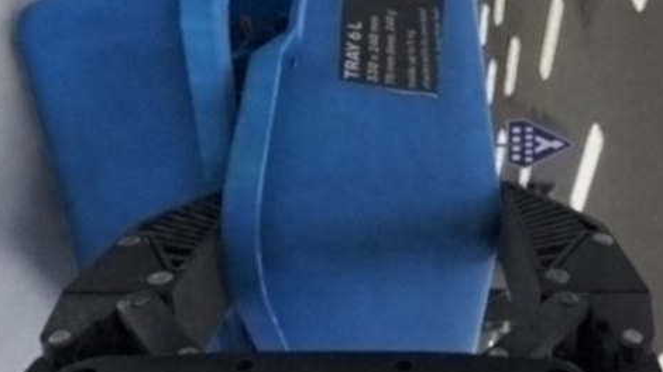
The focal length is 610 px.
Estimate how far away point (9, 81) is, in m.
0.21
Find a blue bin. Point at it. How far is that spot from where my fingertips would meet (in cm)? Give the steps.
Where the fingertips would meet: pixel (381, 203), depth ≈ 21.4 cm
Blue bin: pixel (342, 159), depth ≈ 18.6 cm
Forward = object depth − fingertip depth = 18.6 − 21.4 = -2.8 cm
Right of the fingertips ≈ -1.0 cm
Down from the fingertips ≈ -1.6 cm
Total distance = √(forward² + right² + down²) = √((-2.8)² + (-1.0)² + (-1.6)²) = 3.4 cm
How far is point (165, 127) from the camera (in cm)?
20.7
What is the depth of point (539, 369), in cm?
8.7
